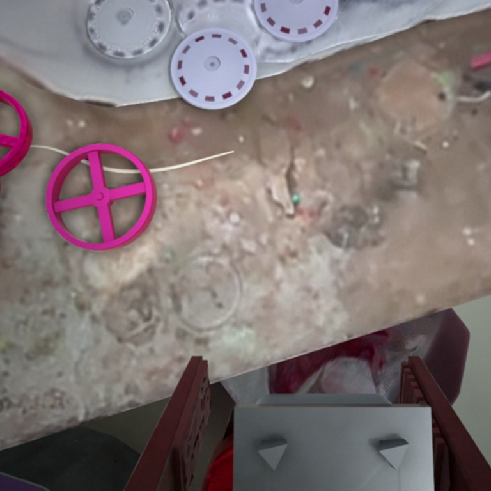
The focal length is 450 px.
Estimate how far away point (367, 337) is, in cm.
75.4
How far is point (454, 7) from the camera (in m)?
0.28
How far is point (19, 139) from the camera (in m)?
0.27
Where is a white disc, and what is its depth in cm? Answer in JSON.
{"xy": [209, 54], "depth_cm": 27.1}
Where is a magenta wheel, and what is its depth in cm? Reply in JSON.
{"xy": [55, 181], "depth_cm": 26.8}
